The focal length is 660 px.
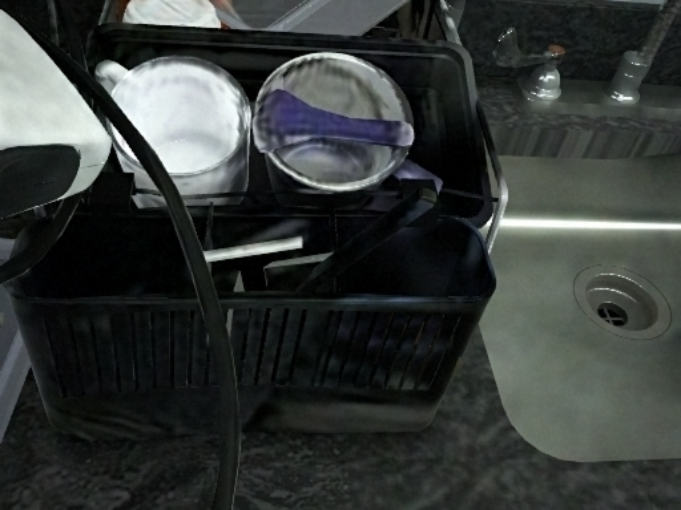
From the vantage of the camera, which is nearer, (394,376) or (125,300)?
(125,300)

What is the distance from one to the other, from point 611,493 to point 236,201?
0.319 meters

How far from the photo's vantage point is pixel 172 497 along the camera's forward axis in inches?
16.10

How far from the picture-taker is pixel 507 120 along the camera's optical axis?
2.452 ft

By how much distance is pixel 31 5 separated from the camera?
0.692m

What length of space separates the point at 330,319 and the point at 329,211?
6.2 cm

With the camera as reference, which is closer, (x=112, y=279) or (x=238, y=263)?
(x=238, y=263)

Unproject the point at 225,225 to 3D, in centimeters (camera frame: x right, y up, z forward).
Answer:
(-6.5, 1.7, 36.9)

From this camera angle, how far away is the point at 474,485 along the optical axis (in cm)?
43.8

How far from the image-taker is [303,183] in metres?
0.369

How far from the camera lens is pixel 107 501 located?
1.321 ft

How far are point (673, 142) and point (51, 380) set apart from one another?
719 mm

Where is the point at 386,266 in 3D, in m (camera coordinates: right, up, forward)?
(0.028, -0.007, 0.406)

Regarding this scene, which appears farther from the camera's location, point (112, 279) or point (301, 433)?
point (301, 433)

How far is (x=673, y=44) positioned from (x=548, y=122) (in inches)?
8.01

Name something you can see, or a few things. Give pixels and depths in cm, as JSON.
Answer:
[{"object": "purple utensil", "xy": [297, 121], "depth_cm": 37.7}, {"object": "grey utensil", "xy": [298, 260], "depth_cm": 33.6}, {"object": "white utensil", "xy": [252, 254], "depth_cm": 31.9}, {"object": "black spatula", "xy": [355, 246], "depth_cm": 30.8}]

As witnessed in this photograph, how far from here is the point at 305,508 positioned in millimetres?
414

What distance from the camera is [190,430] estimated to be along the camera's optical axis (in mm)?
425
